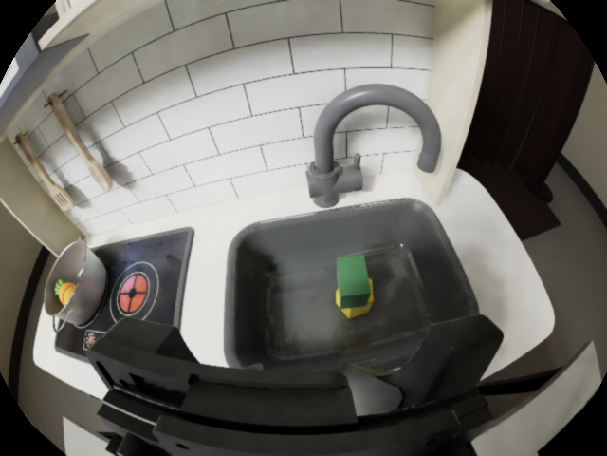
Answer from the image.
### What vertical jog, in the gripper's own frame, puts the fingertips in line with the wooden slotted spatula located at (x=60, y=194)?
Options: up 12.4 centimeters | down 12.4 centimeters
up 12.4 centimeters

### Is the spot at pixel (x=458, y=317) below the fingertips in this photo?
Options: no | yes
no

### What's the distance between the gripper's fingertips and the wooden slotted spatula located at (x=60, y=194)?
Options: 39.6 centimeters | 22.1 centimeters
39.6 centimeters

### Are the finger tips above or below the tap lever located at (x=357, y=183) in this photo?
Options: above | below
below

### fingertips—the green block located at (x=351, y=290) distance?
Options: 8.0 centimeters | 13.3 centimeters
8.0 centimeters

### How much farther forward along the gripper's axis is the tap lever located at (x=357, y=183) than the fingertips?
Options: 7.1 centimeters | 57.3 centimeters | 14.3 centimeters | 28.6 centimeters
14.3 centimeters

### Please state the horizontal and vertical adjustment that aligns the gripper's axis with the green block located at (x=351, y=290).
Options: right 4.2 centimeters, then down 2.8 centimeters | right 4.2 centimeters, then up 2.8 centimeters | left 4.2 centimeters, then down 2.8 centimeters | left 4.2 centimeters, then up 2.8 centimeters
right 4.2 centimeters, then up 2.8 centimeters

